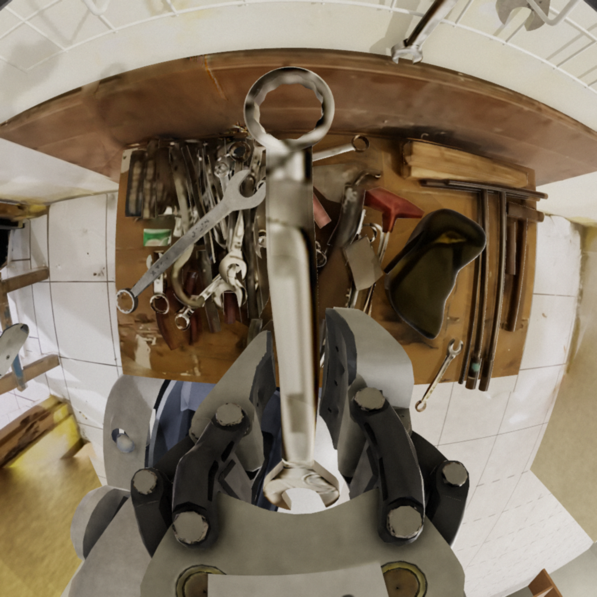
I'd like the distance from the camera to the spot at pixel (211,74).
Options: 0.231 meters | 0.162 meters | 0.330 meters | 0.113 meters
0.231 meters
what is distance of the spot at pixel (261,302) to the camera
Options: 0.394 meters | 0.630 meters
0.394 meters
Let me know whether the long silver wrench at (301,280) is farther from the camera than 0.07 meters.
Options: Yes | No
Yes
Based on this photo, what's the distance between the long silver wrench at (301,280) and the light brown wooden block at (421,158)?
Options: 0.178 meters | 0.311 meters
0.311 meters
Tell me the distance from the camera to the white wire grid rack at (397,10).
Options: 0.143 meters | 0.087 meters | 0.237 meters | 0.052 meters
0.143 meters
